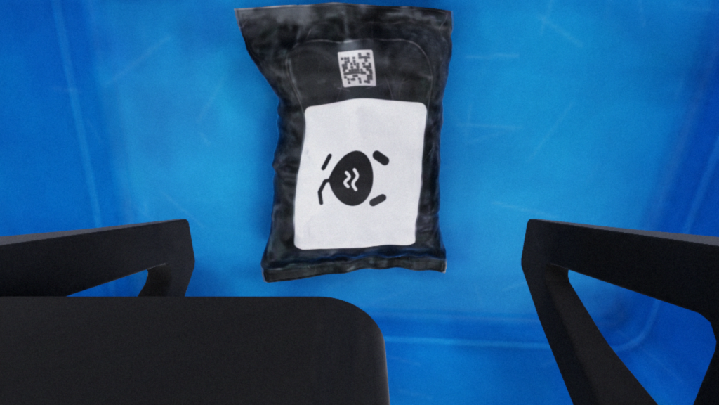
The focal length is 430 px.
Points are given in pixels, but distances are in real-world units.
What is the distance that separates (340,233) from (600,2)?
14.5cm

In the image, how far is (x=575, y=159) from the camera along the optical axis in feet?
0.67

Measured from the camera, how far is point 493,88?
19.3cm

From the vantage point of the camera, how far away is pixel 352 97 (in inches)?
6.53

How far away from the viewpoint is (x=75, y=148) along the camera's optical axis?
183 millimetres

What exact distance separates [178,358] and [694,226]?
0.23 metres

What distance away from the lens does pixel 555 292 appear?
10.3 centimetres

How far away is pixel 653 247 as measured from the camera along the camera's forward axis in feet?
0.23

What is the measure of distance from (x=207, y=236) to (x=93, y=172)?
5.9cm

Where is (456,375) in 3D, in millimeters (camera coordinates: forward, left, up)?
(210, -47, -84)

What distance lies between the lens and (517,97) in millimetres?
194

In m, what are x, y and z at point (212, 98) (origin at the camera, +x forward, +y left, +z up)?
(0.194, 0.066, 0.047)

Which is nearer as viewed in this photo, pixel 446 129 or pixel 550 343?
pixel 550 343

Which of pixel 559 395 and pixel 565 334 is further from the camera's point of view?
pixel 559 395

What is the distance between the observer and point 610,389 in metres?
0.09

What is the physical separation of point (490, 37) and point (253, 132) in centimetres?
11.3
